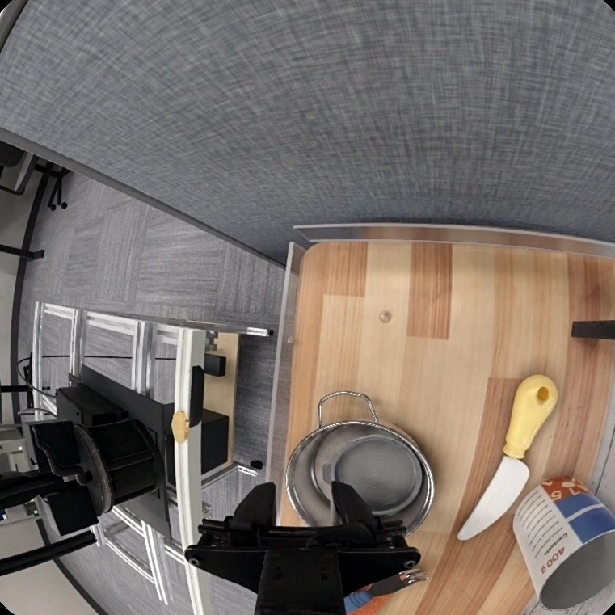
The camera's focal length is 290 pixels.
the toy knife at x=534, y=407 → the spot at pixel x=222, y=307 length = 95 centimetres
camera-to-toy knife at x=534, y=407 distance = 13 centimetres
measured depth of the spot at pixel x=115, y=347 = 122 centimetres
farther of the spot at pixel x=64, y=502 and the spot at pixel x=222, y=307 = the spot at pixel x=222, y=307
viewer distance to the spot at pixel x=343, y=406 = 20 centimetres
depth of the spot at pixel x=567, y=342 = 14 centimetres
